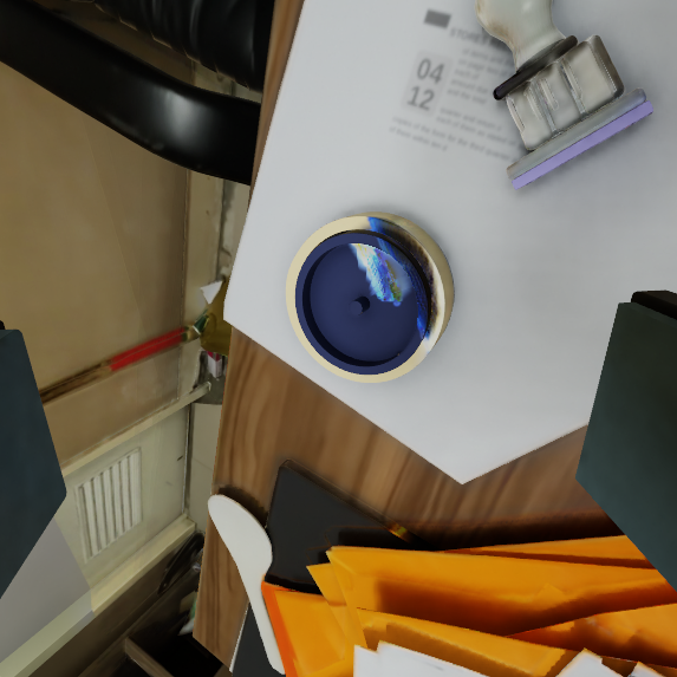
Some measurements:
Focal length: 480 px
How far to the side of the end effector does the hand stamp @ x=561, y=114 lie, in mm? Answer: Right by 94 mm
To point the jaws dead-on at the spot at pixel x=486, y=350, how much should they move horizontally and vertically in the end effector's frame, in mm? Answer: Right by 98 mm / down by 56 mm
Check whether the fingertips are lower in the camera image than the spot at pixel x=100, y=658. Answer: No
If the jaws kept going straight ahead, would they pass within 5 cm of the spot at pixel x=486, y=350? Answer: No
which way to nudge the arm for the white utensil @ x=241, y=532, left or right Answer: Left
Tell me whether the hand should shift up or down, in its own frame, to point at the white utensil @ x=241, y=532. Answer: Down
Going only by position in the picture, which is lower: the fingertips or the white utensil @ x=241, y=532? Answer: The white utensil @ x=241, y=532
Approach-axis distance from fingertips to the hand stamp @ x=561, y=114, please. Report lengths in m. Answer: 0.136 m
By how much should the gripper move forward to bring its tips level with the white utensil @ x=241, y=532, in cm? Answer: 25.3 cm
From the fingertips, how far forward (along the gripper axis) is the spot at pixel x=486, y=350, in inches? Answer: 6.6 in
